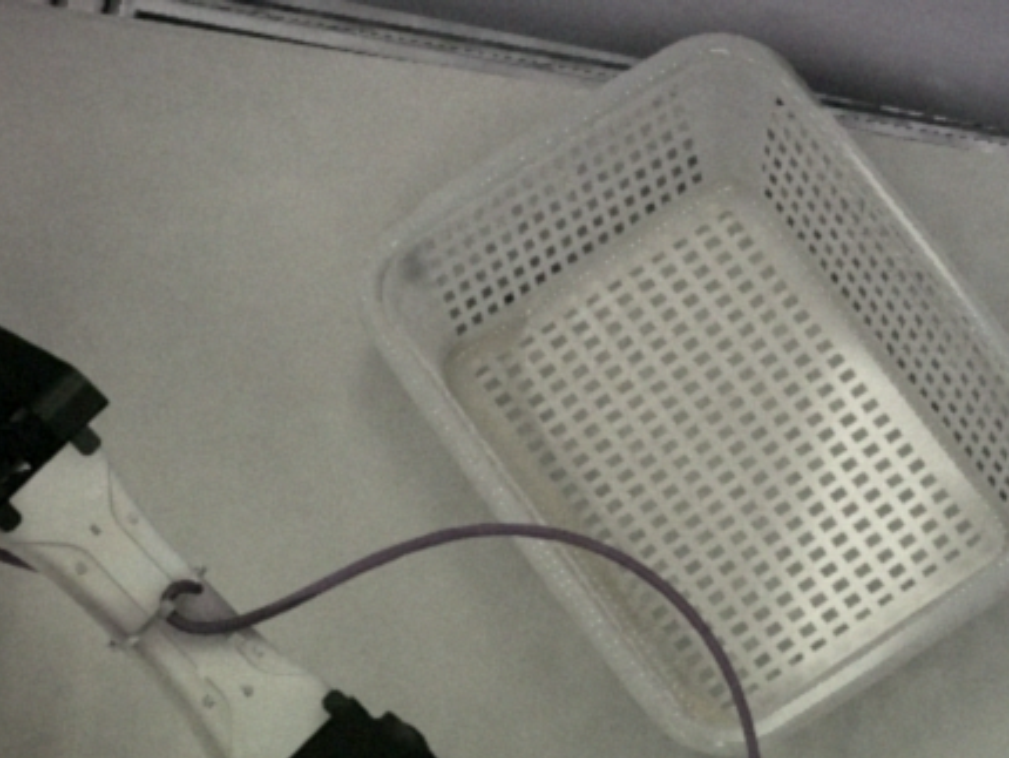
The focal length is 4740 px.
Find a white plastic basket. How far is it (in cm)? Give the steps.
Position in the image: (397, 322)
Edges: (530, 130), (921, 652)
Apparent size = √((921 - 530)² + (652 - 130)²) = 652 px
Physical size ≈ 35.6 cm
Distance from the camera = focal length × physical size / apparent size = 4740 × 35.6 / 652 = 258.8 cm
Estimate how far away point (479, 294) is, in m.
2.562
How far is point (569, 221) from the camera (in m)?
2.563
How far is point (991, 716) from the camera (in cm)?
249.9
